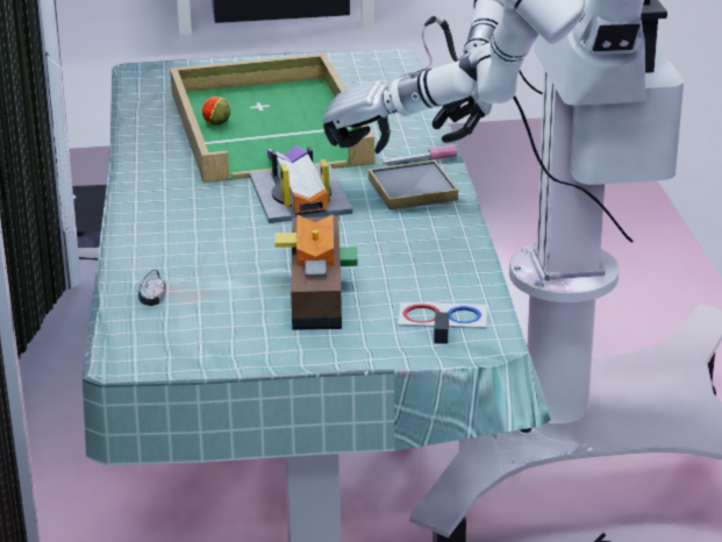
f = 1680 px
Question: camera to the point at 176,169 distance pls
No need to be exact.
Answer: 2.9 metres.

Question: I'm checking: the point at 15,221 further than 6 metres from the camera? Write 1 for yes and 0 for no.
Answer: 0

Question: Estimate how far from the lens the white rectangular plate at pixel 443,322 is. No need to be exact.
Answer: 2.4 metres.

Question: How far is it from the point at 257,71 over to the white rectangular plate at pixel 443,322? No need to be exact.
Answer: 1.0 metres.

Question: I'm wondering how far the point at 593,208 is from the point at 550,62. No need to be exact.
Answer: 0.3 metres.

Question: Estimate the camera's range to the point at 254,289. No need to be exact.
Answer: 2.5 metres.

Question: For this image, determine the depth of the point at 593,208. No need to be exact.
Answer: 2.9 metres.

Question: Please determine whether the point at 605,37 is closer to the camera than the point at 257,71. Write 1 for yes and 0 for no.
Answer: 1

